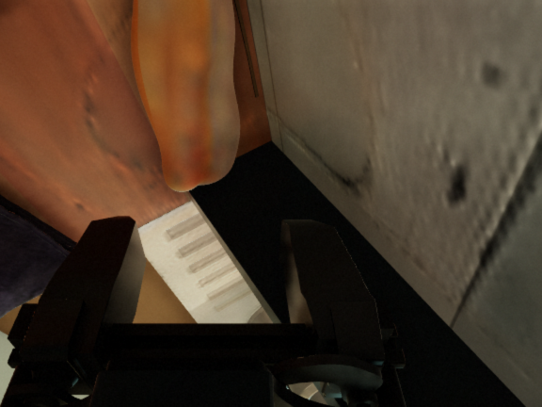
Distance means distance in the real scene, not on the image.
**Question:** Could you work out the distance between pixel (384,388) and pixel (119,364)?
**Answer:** around 6.5 cm

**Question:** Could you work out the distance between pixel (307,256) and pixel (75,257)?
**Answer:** around 6.7 cm

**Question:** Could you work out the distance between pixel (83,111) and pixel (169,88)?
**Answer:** around 4.0 cm

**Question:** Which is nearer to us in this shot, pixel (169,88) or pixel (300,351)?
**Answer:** pixel (300,351)

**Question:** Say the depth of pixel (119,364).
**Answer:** around 6.6 cm

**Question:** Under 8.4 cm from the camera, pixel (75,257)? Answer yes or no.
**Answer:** no

